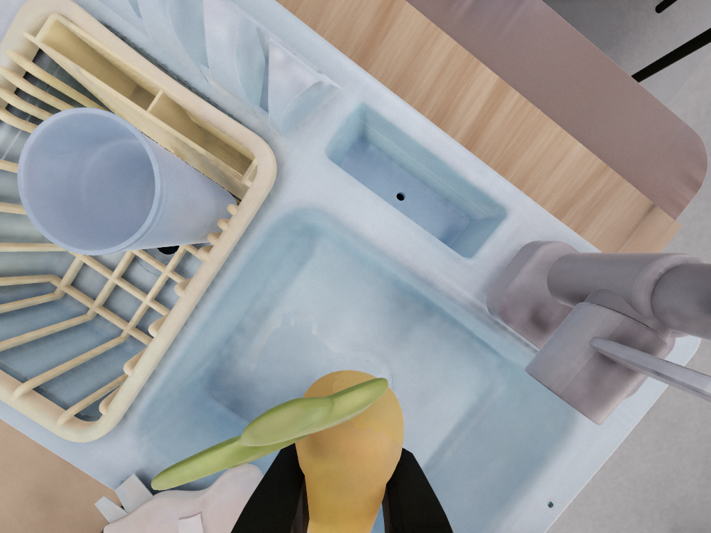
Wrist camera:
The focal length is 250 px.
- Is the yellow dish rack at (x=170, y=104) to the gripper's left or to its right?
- Left, that's it.
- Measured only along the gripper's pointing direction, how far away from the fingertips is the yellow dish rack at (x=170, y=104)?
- Roughly 2.6 centimetres.
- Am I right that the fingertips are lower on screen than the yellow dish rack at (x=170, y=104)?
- Yes.
